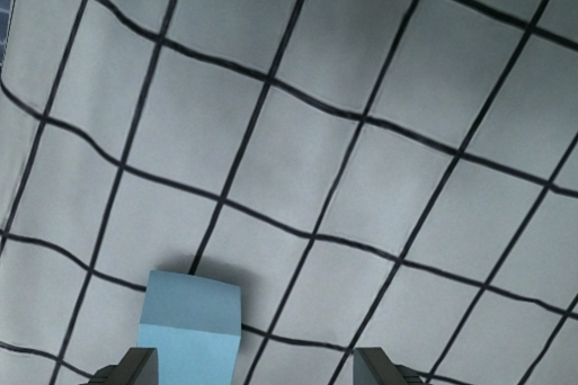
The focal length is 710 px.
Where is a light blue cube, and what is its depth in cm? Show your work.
Position in the image: (189, 373)
Edge pixels: (138, 333), (238, 347)
Span in pixels = √((238 − 138)² + (347 − 333)²) = 101 px
Physical span ≈ 3.5 cm
Depth = focal length × physical span / span in pixels = 710 × 3.5 / 101 = 24.6 cm
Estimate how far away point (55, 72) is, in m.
0.255
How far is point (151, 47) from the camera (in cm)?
23.4
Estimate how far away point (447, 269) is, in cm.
27.8
